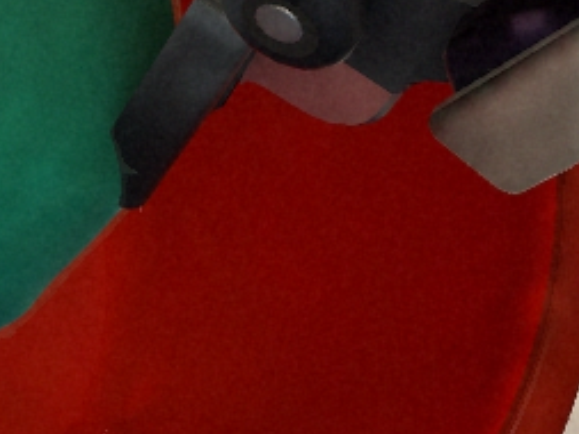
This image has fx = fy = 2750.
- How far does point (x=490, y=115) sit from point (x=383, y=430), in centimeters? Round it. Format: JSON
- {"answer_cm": 8}
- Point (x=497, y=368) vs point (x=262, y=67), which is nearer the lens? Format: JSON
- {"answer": "point (x=262, y=67)"}
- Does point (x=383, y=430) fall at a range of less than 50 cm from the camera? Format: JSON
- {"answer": true}
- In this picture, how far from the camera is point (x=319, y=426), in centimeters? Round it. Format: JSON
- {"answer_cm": 29}
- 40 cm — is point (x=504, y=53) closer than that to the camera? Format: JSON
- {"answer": true}
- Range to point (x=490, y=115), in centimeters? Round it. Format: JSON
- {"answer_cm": 21}
